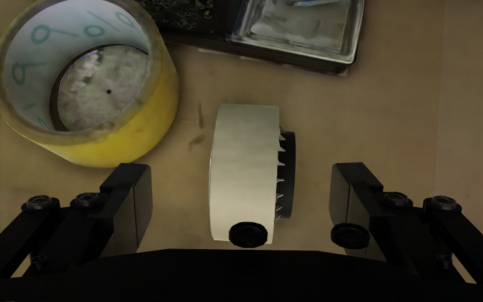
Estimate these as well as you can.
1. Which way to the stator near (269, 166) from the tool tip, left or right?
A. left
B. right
B.
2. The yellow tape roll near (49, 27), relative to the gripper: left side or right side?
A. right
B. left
B.
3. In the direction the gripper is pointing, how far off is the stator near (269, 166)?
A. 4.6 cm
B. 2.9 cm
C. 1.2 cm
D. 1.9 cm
A.
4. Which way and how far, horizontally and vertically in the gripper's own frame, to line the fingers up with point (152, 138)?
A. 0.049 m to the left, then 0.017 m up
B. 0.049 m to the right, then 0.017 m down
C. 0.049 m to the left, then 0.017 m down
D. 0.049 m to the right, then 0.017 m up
C.
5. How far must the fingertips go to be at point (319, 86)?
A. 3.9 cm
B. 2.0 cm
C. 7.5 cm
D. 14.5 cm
D.
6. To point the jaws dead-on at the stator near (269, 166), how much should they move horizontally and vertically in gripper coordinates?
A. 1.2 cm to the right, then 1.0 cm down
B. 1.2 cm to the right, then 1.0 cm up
A.
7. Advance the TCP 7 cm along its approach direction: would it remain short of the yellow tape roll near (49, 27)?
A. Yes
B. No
A.
